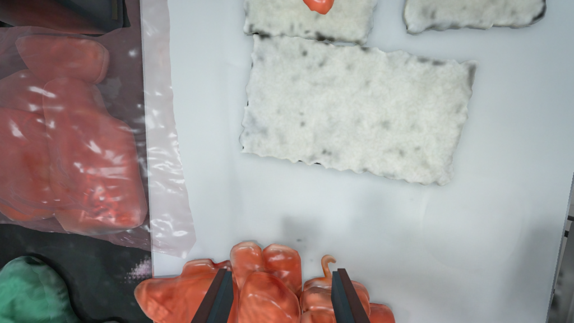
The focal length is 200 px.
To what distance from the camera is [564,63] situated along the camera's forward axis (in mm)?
170

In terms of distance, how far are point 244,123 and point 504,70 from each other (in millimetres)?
230

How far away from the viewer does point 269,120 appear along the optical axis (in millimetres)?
179

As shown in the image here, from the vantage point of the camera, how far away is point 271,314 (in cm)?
16.4

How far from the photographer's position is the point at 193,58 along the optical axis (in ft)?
0.607

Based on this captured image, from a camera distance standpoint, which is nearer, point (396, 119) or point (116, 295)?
point (396, 119)

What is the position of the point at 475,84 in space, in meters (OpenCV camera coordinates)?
(0.165, -0.067, 0.176)

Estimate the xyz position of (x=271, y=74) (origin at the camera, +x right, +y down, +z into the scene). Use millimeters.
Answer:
(-14, -76, 176)

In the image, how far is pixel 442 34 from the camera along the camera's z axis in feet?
0.566

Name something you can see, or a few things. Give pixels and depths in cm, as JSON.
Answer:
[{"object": "rice covered sheet", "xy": [341, 127], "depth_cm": 17.7}, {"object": "salmon fillet", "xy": [324, 281], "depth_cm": 19.2}]

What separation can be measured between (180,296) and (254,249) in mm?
81

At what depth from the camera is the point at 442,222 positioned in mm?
190

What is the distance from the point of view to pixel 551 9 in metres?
0.167

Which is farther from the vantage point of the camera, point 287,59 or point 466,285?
point 466,285

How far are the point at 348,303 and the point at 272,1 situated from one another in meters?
0.219

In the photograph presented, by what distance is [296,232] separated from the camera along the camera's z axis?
198mm

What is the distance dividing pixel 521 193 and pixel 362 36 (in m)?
0.203

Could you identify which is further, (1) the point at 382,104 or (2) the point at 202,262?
(2) the point at 202,262
